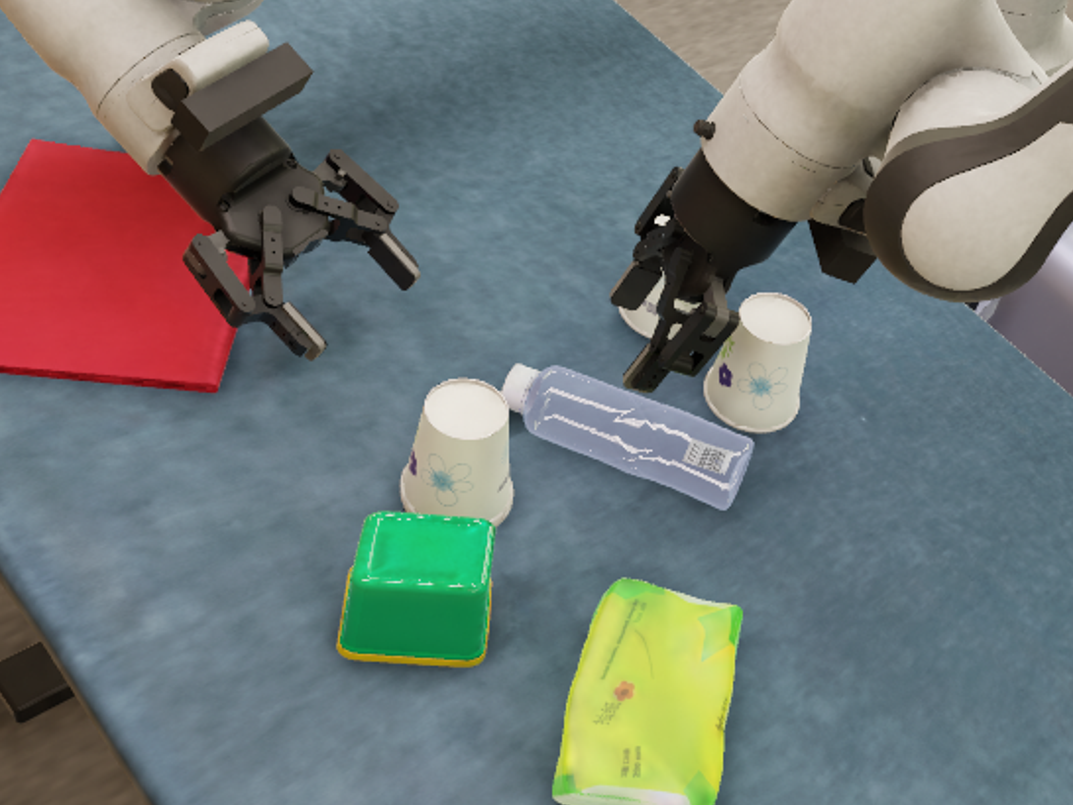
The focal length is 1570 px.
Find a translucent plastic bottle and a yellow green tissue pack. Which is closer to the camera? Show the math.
Translucent plastic bottle: at (635, 432), depth ≈ 108.3 cm
Yellow green tissue pack: at (651, 743), depth ≈ 93.5 cm
Depths: 93.5 < 108.3
Answer: yellow green tissue pack
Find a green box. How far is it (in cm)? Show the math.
Pixel: (419, 584)
Edges: (411, 657), (423, 514)
Size in pixels = √((423 − 411)² + (657 − 514)²) = 144 px
Physical size ≈ 9.0 cm
Distance from the camera = focal length × physical size ÷ size in pixels = 1570 × 9.0 ÷ 144 = 98.1 cm
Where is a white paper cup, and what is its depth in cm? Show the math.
Pixel: (445, 462)
Edges: (414, 442), (508, 455)
Size in pixels = √((508 − 414)² + (455 − 442)²) = 95 px
Physical size ≈ 6.1 cm
Distance from the camera = focal length × physical size ÷ size in pixels = 1570 × 6.1 ÷ 95 = 100.8 cm
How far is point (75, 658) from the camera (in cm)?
93.8
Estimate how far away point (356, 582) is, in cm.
93.4
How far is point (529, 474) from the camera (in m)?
1.10
